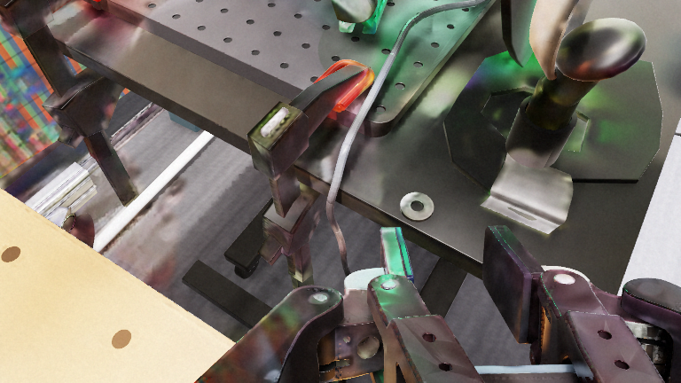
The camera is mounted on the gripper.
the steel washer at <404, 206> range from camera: 0.283 metres
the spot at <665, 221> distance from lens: 1.268 metres
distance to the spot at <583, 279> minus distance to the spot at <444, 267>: -0.960 metres
